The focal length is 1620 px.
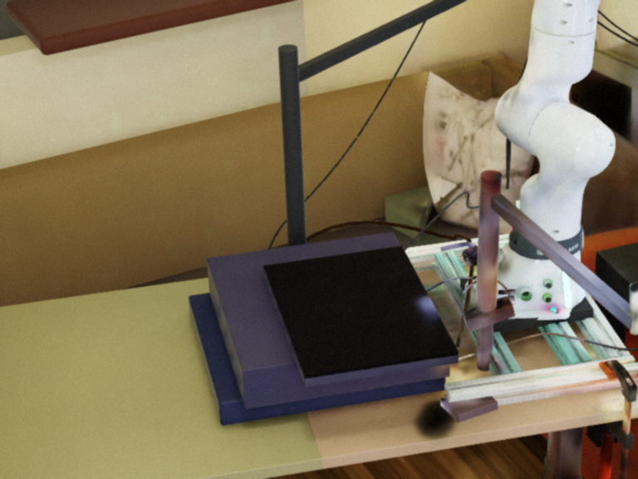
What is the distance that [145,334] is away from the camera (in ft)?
9.904

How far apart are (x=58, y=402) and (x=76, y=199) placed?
121.5 cm

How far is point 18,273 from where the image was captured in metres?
3.963

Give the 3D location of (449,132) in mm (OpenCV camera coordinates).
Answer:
(334, -274, 4158)

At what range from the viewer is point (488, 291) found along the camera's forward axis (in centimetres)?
278.9

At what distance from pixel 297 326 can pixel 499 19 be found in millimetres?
2027

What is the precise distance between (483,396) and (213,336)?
50.1 cm

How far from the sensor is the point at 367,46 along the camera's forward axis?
10.166ft

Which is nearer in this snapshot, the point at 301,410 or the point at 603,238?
the point at 301,410

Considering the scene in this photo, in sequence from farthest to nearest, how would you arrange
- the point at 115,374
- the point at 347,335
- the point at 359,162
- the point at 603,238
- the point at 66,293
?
1. the point at 359,162
2. the point at 66,293
3. the point at 603,238
4. the point at 115,374
5. the point at 347,335

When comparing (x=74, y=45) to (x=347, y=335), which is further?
(x=74, y=45)

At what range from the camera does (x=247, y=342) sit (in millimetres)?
2750

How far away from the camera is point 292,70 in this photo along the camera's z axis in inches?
116.11

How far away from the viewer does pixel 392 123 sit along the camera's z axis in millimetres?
4301

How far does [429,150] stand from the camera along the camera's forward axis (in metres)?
4.172

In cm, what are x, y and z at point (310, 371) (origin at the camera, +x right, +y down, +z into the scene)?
(-1.4, 21.4, 262.5)

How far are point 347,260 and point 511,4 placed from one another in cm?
181.9
